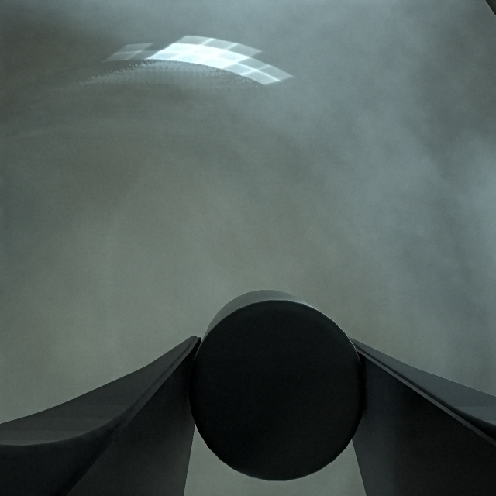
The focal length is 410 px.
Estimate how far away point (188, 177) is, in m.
0.24
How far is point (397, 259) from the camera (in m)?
0.20
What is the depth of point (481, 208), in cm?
16.1
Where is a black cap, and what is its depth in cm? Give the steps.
Pixel: (266, 347)
Opposite edges: (238, 471), (315, 308)
Span in the image = sqrt((315 - 238)^2 + (471 - 308)^2) = 180 px
Physical span: about 4.1 cm
Distance from the camera = focal length * physical span / span in the image = 410 * 4.1 / 180 = 9.3 cm
